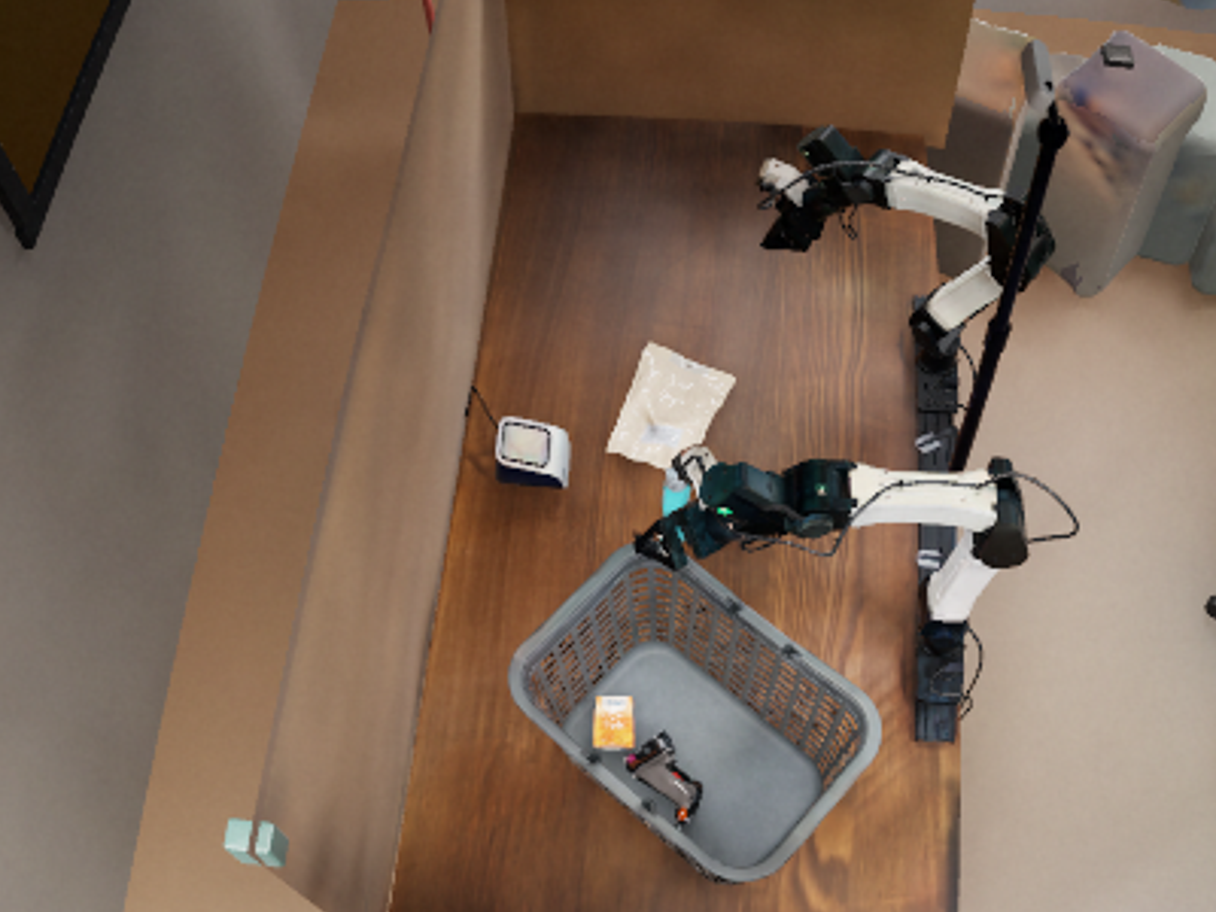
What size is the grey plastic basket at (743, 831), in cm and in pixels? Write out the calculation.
True size ≈ 43.7 cm
Opposite edges: (567, 599), (823, 818)
Size in the image = √((823 - 567)² + (818 - 599)²) = 337 px
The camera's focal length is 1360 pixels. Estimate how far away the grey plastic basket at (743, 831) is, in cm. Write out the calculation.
Depth = focal length × true size / size in the image = 1360 × 43.7 / 337 = 176.4 cm
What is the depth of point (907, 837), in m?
1.849
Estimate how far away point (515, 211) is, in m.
2.437
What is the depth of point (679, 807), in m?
1.880
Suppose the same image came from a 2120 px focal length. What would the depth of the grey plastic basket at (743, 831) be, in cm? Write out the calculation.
Depth = focal length × true size / size in the image = 2120 × 43.7 / 337 = 274.9 cm
